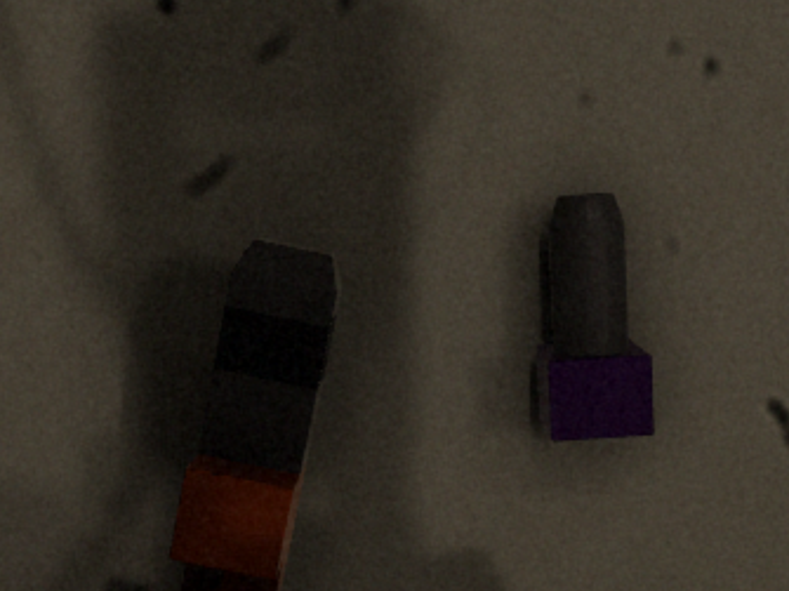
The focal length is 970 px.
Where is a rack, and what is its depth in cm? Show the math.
Pixel: (279, 314)
Opposite edges: (193, 460), (301, 482)
Size in pixels = sqrt((301 - 193)**2 + (482 - 460)**2) = 110 px
True size ~ 1.8 cm
Depth = focal length * true size / size in pixels = 970 * 1.8 / 110 = 15.9 cm
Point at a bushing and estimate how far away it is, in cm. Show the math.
Pixel: (585, 300)
Opposite edges: (588, 193), (597, 437)
Size in pixels = sqrt((597 - 588)**2 + (437 - 193)**2) = 244 px
True size ~ 4.7 cm
Depth = focal length * true size / size in pixels = 970 * 4.7 / 244 = 18.7 cm
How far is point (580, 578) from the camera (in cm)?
21.5
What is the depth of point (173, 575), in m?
0.215
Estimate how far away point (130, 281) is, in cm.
20.4
